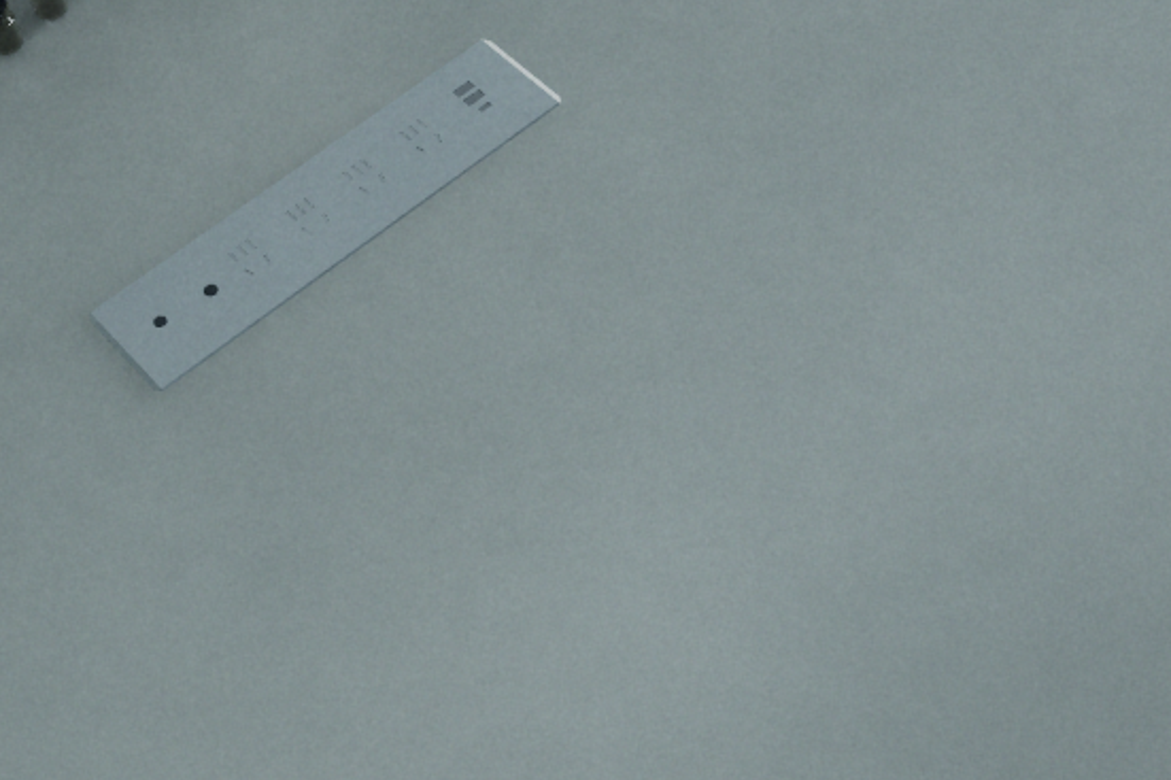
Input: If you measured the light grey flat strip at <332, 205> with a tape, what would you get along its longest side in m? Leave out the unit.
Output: 0.296
